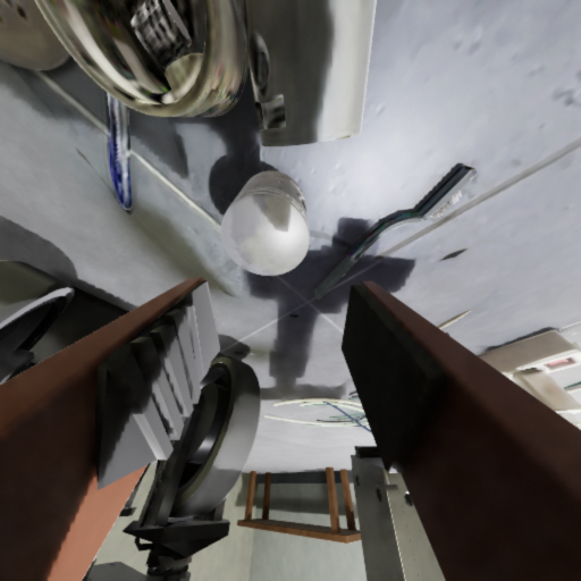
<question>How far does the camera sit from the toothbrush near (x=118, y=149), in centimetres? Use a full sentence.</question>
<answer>The toothbrush near (x=118, y=149) is at a depth of 12.9 centimetres.</answer>
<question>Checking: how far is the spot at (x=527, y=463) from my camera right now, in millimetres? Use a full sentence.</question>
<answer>Looking through the camera, the spot at (x=527, y=463) is about 17 millimetres away.</answer>
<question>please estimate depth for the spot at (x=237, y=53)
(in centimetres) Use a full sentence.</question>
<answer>The estimated depth of the spot at (x=237, y=53) from the camera is 8.6 centimetres.</answer>
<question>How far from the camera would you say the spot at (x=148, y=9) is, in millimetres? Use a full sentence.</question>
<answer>The camera sees the spot at (x=148, y=9) at a depth of 81 millimetres.</answer>
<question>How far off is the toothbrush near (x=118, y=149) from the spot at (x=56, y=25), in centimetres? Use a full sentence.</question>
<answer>A string stretched from the spot at (x=56, y=25) to the toothbrush near (x=118, y=149) would measure 8.0 centimetres.</answer>
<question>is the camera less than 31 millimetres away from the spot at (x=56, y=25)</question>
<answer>Nope</answer>
